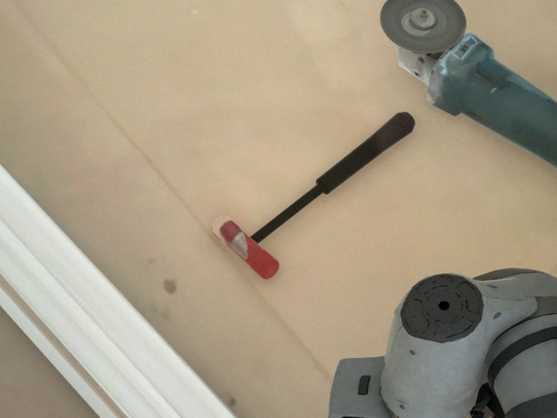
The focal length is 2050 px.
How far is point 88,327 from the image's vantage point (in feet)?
7.147

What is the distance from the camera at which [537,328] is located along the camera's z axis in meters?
1.765

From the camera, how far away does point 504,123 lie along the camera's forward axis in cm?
239.7

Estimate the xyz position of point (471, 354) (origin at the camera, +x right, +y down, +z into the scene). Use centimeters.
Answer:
(16.5, 12.4, 174.1)

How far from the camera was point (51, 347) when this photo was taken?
7.139 feet

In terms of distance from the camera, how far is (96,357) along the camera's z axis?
2178 millimetres

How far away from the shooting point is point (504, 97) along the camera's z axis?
239.1 centimetres

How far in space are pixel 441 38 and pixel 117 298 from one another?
0.519 meters

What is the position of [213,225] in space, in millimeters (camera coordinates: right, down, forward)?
(-74, 18, 2312)

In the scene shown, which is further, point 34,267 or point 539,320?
point 34,267

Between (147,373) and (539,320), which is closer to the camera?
(539,320)

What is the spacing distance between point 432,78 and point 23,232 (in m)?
0.520

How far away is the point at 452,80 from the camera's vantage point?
240.5cm

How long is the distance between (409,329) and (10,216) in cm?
69.2

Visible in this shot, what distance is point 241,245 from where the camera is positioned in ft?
7.520

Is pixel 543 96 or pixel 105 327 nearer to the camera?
pixel 105 327

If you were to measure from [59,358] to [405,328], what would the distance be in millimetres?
555
